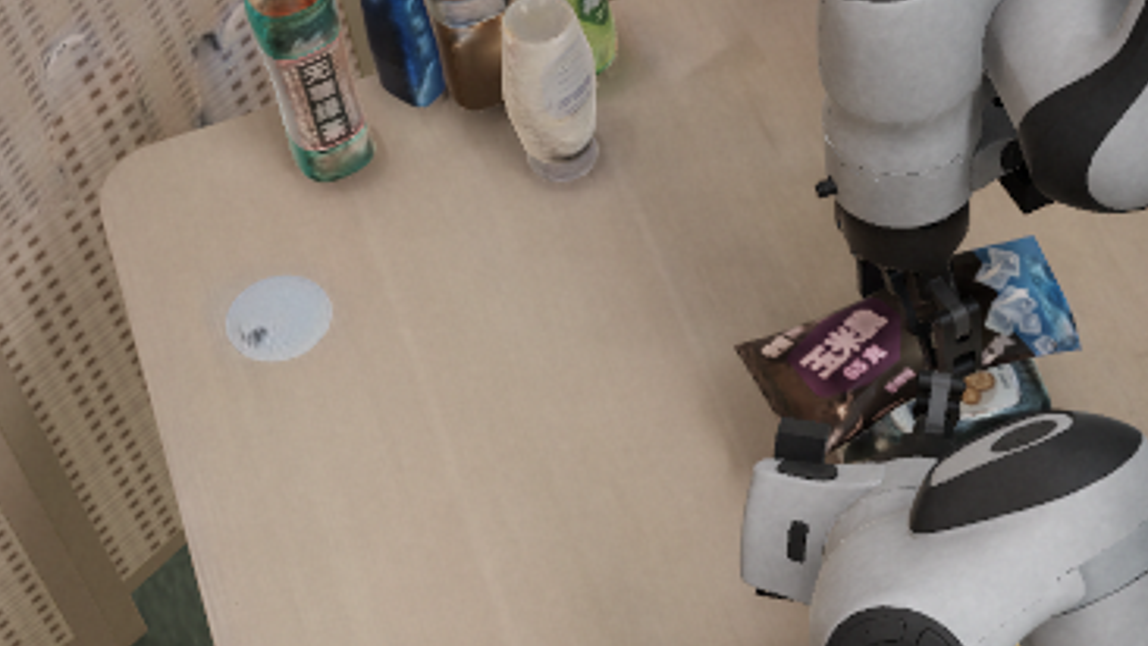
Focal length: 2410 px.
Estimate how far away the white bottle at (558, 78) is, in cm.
171.8
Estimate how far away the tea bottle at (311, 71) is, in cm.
166.8
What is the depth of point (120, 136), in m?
2.021
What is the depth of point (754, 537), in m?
1.211
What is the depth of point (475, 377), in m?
1.637
